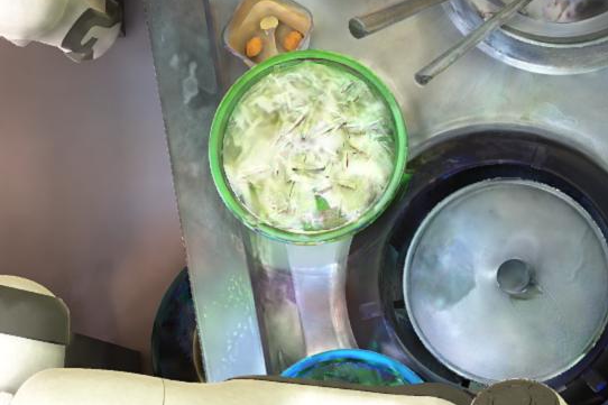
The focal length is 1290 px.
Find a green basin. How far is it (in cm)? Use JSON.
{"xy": [241, 211], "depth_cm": 154.0}
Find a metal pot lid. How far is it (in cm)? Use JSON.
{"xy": [482, 268], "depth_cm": 150.3}
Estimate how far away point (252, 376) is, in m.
1.110
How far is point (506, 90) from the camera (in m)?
1.667
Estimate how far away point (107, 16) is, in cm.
171.6
